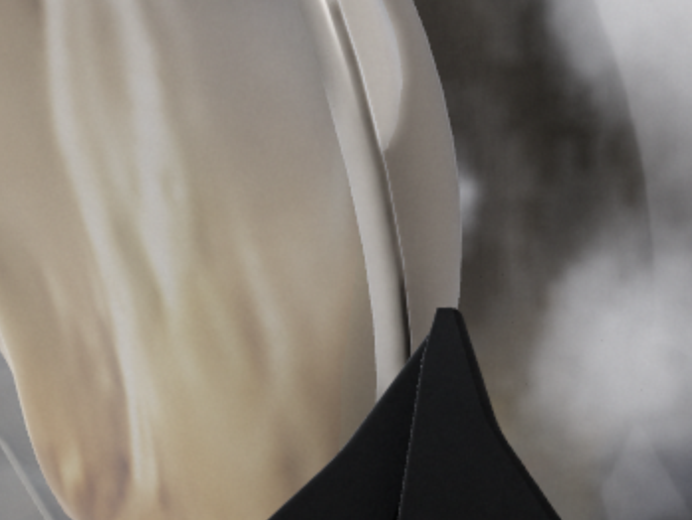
Of the two, the point at x=431, y=165 and the point at x=449, y=330, which one is farther back?
point at x=431, y=165
I'm wondering how far the point at x=455, y=116 is from the point at x=439, y=100. [centimeters] Leave out the unit.
1.7
Taking depth into account, what's the distance between the point at x=490, y=120 and the point at x=431, y=165? [centimeters] Leave out the unit.
2.2
